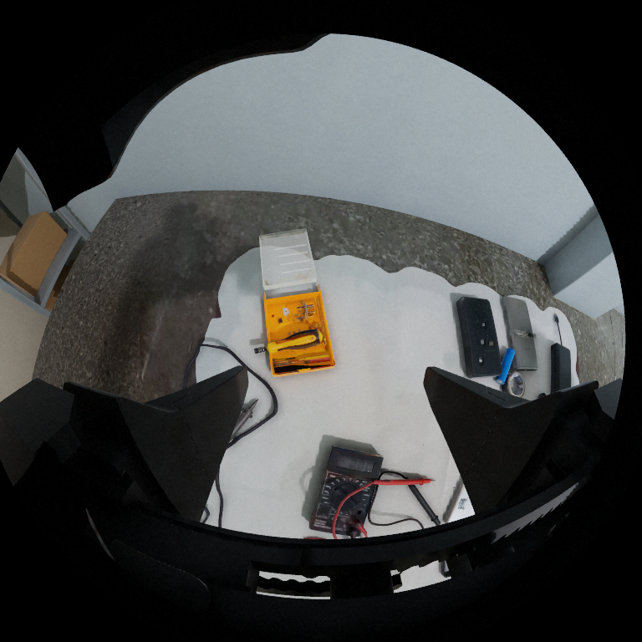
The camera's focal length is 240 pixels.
Question: Where's the black power cord at pixel [185, 378] relative to you, gripper frame, all three ways? Use a full sentence.
Answer: For the jaws to reach the black power cord at pixel [185, 378], they need to travel 21.1cm to the left, 11.2cm down and 17.9cm forward.

Question: How far must you still advance to be level with the yellow black screwdriver at pixel [304, 338]? Use a full sentence.
Answer: The along-axis distance from the fingertips to the yellow black screwdriver at pixel [304, 338] works out to 19.6cm.

Question: Which of the black power bank at pixel [486, 339] and the plastic container at pixel [287, 323] is closer to the fingertips of the robot arm? Use a full sentence.
Answer: Looking at the black power bank at pixel [486, 339] and the plastic container at pixel [287, 323], the one closer to the robot's fingers is the plastic container.

Question: Between point [516, 335] and point [293, 430], which sits closer to the tool tip? Use a full sentence.
Answer: Of point [516, 335] and point [293, 430], the one with less distance to the fingertips is point [293, 430].

Question: Tell me if the tool tip is pointed at the yellow black screwdriver at pixel [304, 338] with no more than 3cm of miss.
Answer: No

Question: In the wrist camera, up or down from the end effector centerline, how far is point [212, 231]? Use a full sentence.
Answer: For the arm to point straight at point [212, 231], its up/down shift in the gripper's own frame is 11.0cm up.

